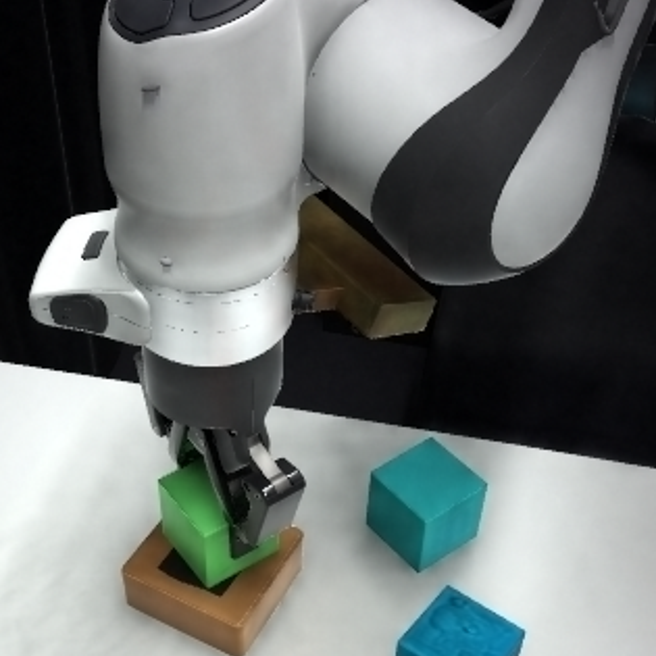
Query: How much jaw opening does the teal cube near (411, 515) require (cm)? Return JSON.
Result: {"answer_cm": 8.0}
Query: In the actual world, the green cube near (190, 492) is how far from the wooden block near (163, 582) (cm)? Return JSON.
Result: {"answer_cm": 6.3}
